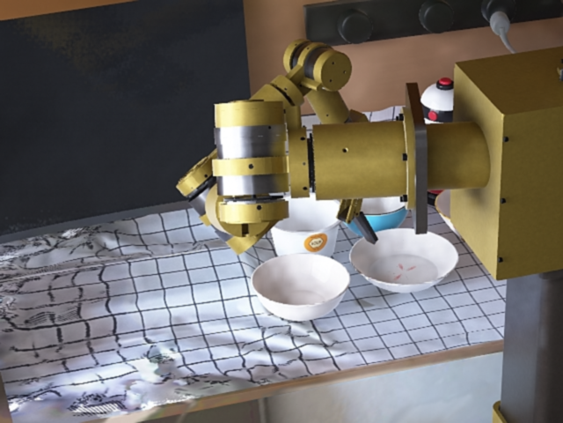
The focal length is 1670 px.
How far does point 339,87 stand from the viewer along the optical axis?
8.545ft

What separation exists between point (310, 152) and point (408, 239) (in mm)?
795

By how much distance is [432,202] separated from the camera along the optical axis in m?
3.121

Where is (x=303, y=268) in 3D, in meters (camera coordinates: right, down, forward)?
(0.039, 0.098, 2.885)

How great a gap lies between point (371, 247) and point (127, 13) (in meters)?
0.594

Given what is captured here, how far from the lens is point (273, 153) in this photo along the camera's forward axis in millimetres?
2210

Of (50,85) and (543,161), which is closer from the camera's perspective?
(543,161)

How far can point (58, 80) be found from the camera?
282.5 cm

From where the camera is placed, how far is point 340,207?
9.223 ft

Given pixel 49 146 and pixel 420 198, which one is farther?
pixel 49 146

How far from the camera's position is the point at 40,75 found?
110.65 inches

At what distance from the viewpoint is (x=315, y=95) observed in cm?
267.9

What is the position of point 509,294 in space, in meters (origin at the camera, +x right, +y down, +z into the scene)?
(0.334, 0.122, 2.440)

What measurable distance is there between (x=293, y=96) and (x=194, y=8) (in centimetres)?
35.4

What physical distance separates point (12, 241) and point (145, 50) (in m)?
0.402

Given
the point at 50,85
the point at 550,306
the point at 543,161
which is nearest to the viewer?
the point at 543,161

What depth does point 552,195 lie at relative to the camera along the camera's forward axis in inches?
87.03

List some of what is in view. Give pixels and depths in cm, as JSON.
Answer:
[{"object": "white dish", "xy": [399, 261], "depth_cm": 295.1}, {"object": "white bowl", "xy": [303, 281], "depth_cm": 288.3}]
